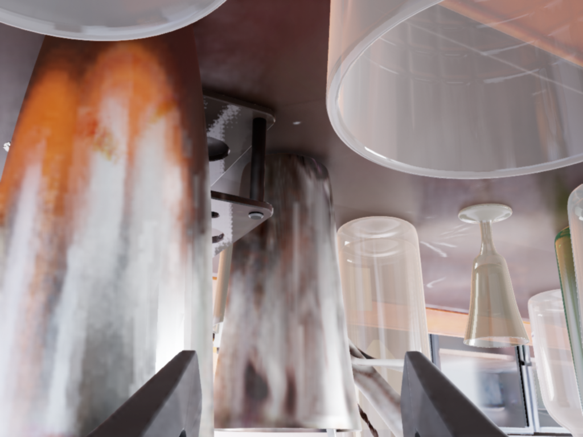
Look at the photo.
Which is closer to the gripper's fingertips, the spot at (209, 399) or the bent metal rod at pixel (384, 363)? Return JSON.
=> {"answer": "spot at (209, 399)"}
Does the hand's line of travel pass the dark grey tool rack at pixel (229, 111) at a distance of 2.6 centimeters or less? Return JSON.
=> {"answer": false}
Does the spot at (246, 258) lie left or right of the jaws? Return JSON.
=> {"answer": "left"}
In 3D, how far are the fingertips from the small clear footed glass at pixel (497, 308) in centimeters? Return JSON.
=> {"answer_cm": 35.2}
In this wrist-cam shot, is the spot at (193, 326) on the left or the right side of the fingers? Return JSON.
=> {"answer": "left"}
